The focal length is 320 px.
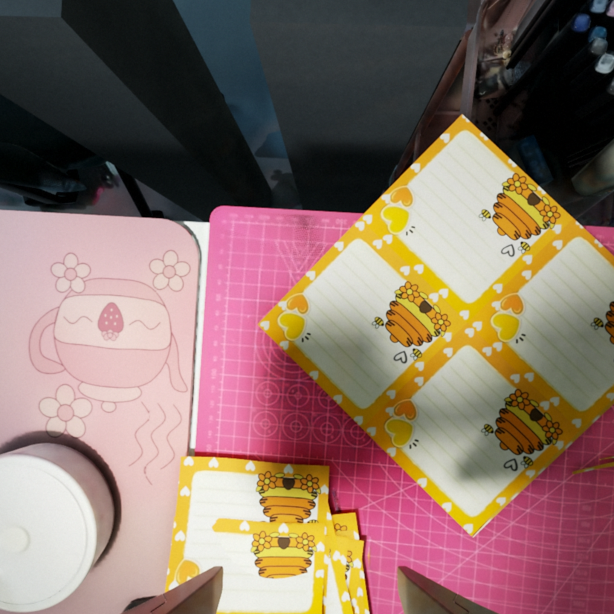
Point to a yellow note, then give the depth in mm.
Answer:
(241, 600), 200 mm

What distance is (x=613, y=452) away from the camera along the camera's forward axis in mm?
200

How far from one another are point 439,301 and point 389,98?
0.639ft

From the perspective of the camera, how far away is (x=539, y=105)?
1.082ft

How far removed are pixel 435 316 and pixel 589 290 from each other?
9.5cm

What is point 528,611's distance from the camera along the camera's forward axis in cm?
20.6

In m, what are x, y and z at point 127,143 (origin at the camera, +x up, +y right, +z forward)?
(0.207, -0.225, 0.406)

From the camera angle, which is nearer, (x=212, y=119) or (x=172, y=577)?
(x=172, y=577)

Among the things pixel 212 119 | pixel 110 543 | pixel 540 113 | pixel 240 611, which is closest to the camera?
pixel 240 611

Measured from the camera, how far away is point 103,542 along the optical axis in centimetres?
21.0

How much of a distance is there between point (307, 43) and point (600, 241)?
23.5 centimetres

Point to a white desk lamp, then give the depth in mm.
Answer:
[15, 557], 201 mm

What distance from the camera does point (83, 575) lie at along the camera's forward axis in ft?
0.65

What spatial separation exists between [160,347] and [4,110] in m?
0.63

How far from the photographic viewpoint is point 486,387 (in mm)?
203

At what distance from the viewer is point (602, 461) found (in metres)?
0.20

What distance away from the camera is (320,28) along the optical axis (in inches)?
8.32

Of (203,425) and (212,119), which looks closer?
(203,425)

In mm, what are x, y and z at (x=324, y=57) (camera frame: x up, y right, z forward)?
(186, 13, 237)
